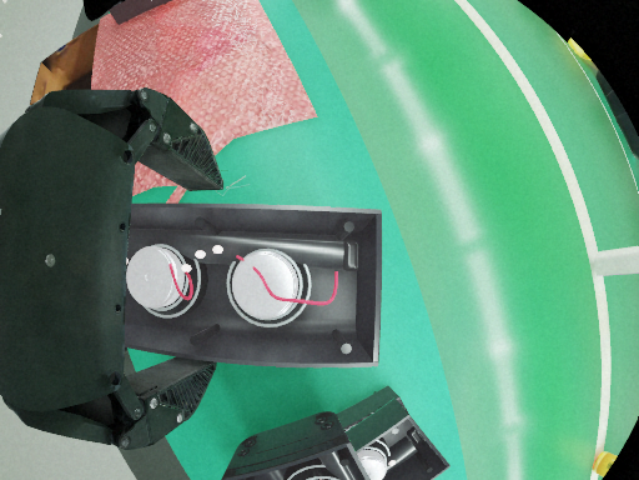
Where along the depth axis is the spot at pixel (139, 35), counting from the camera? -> 14.5 inches.
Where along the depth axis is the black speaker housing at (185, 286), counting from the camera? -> 7.2 inches.
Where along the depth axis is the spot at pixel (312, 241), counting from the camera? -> 7.8 inches.
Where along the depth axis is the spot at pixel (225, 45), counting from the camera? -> 14.6 inches.
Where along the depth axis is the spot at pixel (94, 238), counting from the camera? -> 2.4 inches.
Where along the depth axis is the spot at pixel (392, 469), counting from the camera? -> 9.4 inches.
